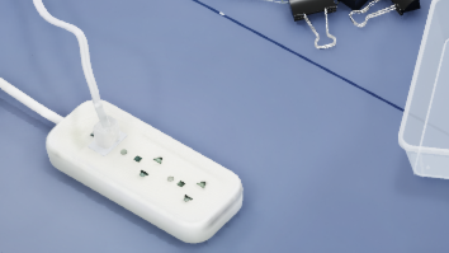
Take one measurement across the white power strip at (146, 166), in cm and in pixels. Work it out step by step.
Actual size ≈ 6.1 cm
Edge pixels: (123, 207), (165, 134)
Size in pixels = sqrt((165 - 123)^2 + (207 - 134)^2) = 84 px
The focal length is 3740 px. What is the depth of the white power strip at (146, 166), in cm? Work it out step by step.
Distance from the camera = focal length * actual size / size in pixels = 3740 * 6.1 / 84 = 271.6 cm
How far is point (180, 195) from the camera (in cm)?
258.7
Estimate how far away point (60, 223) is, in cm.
259.9
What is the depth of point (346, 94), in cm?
267.9
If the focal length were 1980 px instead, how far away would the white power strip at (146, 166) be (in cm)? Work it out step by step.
Distance from the camera = focal length * actual size / size in pixels = 1980 * 6.1 / 84 = 143.8 cm
